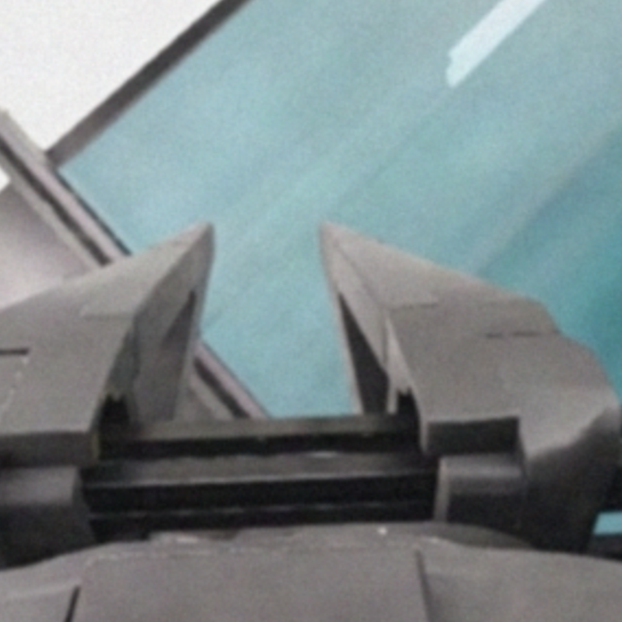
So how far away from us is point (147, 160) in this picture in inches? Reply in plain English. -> Looking through the camera, point (147, 160) is about 12.9 inches away.
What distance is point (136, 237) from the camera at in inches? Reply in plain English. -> The range from the camera to point (136, 237) is 13.0 inches.
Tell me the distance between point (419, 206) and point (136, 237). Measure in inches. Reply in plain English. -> The estimated distance from point (136, 237) to point (419, 206) is 6.4 inches.
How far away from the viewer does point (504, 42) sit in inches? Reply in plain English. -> By my estimate, point (504, 42) is 12.9 inches from the camera.
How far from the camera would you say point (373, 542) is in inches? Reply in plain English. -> The depth at point (373, 542) is 2.4 inches.
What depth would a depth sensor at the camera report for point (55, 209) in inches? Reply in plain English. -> The estimated depth of point (55, 209) from the camera is 12.6 inches.
